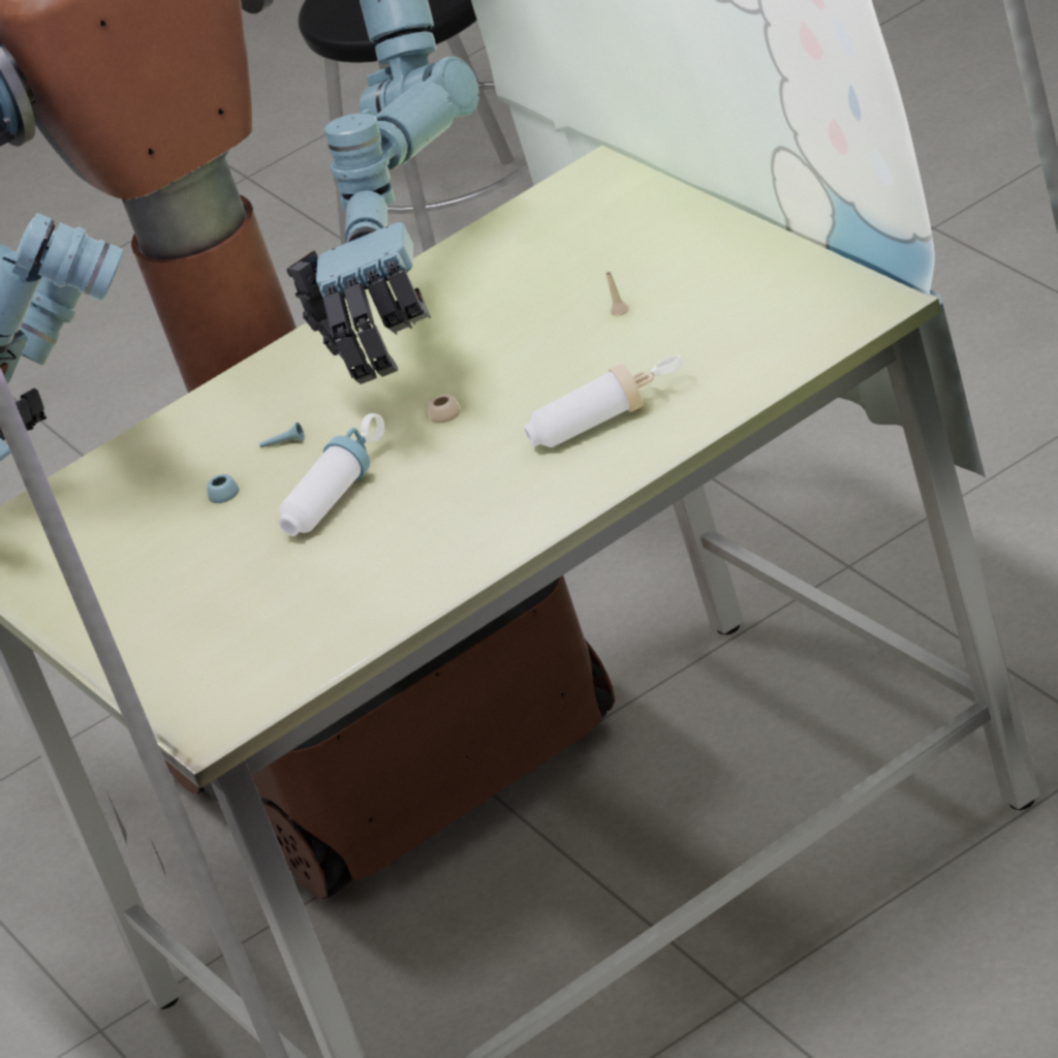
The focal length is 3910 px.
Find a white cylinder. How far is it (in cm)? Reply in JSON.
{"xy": [315, 493], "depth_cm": 437.5}
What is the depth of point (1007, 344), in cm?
567.3
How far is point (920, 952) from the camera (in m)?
4.667
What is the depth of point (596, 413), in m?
4.374
